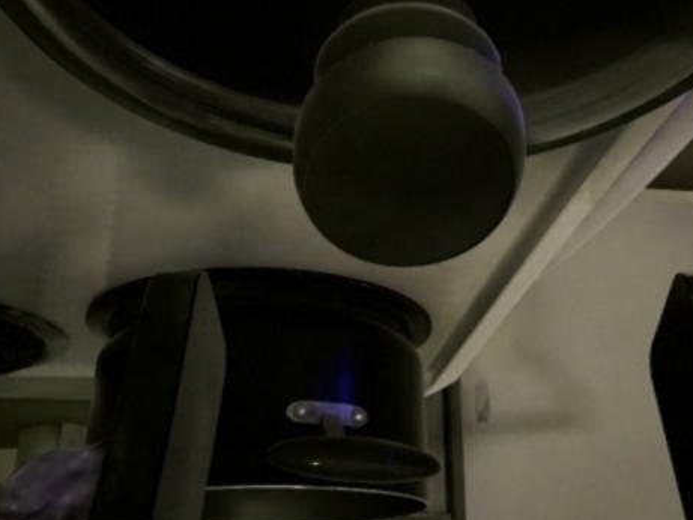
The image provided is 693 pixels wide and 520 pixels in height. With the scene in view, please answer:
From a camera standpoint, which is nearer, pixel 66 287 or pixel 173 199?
pixel 173 199

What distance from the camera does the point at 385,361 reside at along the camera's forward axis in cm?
53.4

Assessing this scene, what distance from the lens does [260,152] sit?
0.684 feet

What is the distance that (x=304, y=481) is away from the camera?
47.6 cm

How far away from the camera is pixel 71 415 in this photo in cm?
81.9

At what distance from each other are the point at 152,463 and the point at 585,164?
0.31 metres

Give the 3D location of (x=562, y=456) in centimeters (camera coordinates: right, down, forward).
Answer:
(50.7, 45.9, 200.4)

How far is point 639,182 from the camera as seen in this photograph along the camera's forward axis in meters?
0.53

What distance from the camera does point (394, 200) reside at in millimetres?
130

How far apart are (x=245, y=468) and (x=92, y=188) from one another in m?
0.17

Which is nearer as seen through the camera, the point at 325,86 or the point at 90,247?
the point at 325,86

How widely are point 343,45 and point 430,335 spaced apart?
51.4cm

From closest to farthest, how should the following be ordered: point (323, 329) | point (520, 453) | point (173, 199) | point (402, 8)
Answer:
point (402, 8)
point (173, 199)
point (323, 329)
point (520, 453)

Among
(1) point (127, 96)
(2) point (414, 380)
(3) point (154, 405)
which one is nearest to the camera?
(3) point (154, 405)

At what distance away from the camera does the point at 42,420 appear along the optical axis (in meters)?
0.83

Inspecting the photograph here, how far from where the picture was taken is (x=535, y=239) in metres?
0.45

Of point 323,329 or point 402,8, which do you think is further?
point 323,329

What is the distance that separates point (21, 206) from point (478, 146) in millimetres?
362

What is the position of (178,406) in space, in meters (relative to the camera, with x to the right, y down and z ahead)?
(-0.020, 0.017, 0.104)

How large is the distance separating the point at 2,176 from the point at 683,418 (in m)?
0.36

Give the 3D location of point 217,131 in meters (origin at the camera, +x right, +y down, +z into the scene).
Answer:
(-0.030, -0.030, 0.201)

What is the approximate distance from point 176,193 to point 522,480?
1.72 m

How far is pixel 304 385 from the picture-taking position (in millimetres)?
497
